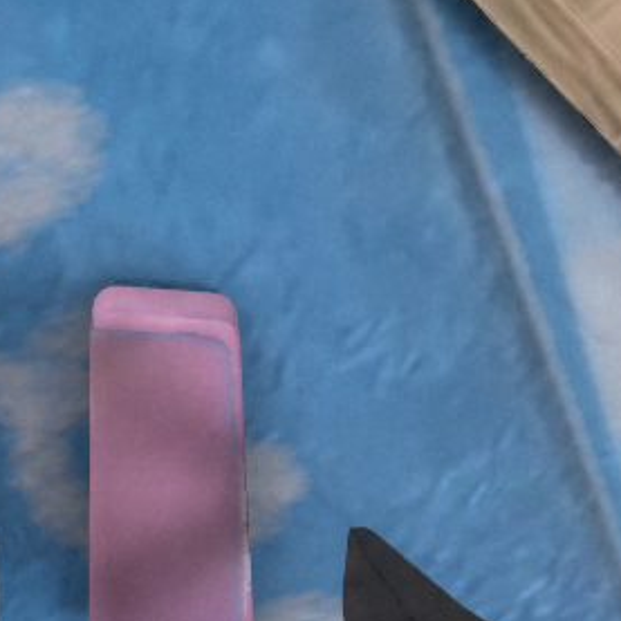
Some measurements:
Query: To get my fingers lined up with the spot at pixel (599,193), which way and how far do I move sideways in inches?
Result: right 2.5
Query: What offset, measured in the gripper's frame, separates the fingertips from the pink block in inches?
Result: left 0.0 / up 1.0 / forward 0.6
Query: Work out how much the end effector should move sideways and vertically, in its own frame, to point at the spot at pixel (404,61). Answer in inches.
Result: right 1.3 / up 2.6
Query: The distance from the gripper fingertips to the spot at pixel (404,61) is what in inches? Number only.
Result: 3.1
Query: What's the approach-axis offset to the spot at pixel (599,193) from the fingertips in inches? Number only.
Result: 1.1
